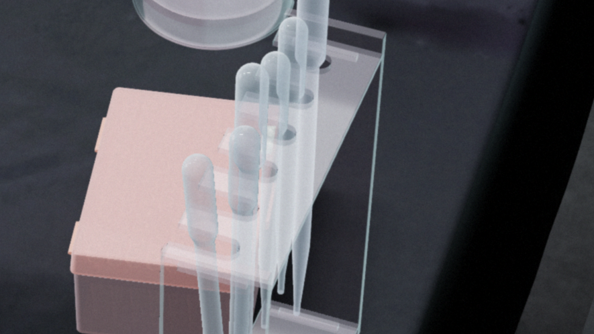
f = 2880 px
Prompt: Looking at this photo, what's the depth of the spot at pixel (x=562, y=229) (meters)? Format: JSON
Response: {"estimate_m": 2.45}

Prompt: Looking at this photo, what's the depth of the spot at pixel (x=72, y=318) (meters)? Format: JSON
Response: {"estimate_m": 1.35}

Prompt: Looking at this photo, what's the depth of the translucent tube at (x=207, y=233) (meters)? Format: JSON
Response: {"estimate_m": 1.13}

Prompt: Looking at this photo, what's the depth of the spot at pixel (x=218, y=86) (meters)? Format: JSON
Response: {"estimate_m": 1.47}

